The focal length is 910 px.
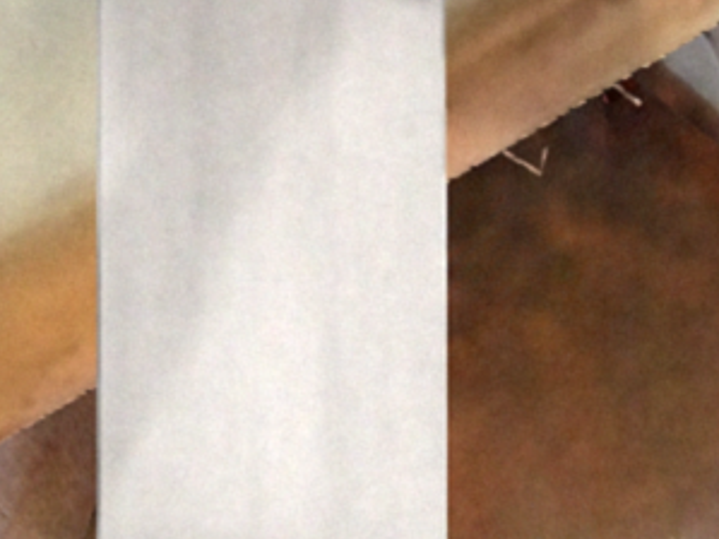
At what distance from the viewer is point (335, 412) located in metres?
0.117

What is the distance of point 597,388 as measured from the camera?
35.9cm

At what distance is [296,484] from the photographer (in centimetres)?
11.8

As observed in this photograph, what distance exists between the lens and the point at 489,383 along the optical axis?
0.401 metres

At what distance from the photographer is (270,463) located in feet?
0.385

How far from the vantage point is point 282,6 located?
0.115 m

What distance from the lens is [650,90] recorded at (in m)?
0.547

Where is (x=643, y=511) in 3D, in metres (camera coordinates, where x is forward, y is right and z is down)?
(0.298, 0.091, 0.077)

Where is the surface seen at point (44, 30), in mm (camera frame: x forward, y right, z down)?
(197, -70, -53)

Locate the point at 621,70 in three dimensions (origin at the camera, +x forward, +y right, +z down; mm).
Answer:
(205, 59, -45)

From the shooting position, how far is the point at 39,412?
24.0 cm

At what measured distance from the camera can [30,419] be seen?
0.791 ft

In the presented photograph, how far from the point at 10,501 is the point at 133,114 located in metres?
0.389
